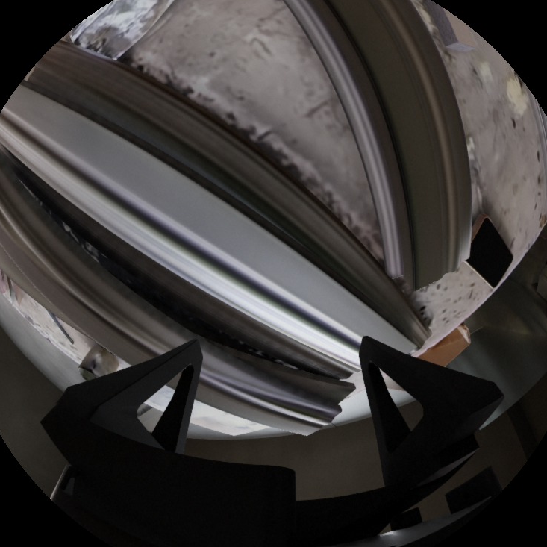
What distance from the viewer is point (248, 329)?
21.0cm

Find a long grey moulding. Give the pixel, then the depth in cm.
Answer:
[86, 170], 10.5 cm

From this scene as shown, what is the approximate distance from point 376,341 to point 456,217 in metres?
0.115

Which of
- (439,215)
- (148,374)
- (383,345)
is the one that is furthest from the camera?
(439,215)

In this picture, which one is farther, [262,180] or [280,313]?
[280,313]

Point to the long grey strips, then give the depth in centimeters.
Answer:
[283,405], 23.5 centimeters

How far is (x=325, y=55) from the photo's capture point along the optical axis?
81 millimetres

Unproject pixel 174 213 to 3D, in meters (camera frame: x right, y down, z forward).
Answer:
(-0.063, -0.038, 0.126)

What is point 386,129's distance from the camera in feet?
0.307

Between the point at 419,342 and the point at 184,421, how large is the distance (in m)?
0.292

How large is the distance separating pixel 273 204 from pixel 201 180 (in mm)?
52

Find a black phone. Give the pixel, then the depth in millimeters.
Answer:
[490, 251], 177 millimeters

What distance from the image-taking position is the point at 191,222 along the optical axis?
13.0 cm

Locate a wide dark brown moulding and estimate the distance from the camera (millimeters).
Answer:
(392, 70), 70 millimeters

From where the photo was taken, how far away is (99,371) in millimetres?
235

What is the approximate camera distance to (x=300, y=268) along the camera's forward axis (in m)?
0.150

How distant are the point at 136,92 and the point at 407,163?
0.191m

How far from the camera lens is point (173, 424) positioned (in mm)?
77

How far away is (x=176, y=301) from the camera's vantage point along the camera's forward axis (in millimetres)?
198

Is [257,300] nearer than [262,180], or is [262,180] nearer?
[262,180]

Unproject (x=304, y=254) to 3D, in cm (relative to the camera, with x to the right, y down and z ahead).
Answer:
(2.2, -1.3, 15.0)
